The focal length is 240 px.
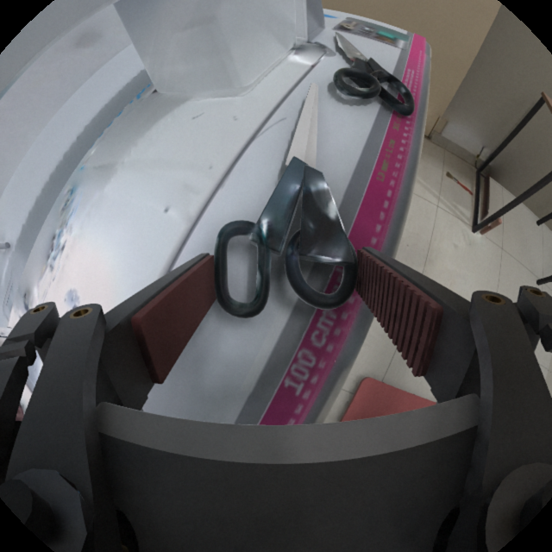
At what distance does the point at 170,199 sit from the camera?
6.15 inches

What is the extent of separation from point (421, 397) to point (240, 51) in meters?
1.065

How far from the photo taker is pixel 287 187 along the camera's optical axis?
12.5 cm

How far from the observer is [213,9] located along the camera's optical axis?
0.295ft

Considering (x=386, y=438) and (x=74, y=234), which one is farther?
(x=74, y=234)

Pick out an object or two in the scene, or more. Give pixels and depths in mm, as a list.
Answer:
- black handled shears (366, 75): 162 mm
- black handled scissors (326, 238): 114 mm

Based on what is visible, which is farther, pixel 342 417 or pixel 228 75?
pixel 342 417

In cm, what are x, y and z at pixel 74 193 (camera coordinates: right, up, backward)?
(-19.3, 7.9, -16.9)

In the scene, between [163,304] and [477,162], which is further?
[477,162]

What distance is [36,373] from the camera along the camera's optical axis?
133 millimetres

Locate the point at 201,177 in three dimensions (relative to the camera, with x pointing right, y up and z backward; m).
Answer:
(-0.053, 0.070, -0.158)

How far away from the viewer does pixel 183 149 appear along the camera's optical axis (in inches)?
6.55

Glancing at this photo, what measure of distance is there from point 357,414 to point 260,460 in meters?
0.925

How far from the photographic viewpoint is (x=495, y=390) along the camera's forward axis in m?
0.017

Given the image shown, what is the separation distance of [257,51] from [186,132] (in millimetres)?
95

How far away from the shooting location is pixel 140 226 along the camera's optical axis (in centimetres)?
15.3

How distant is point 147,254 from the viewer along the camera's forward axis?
0.148 metres

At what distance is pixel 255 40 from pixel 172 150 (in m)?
0.119
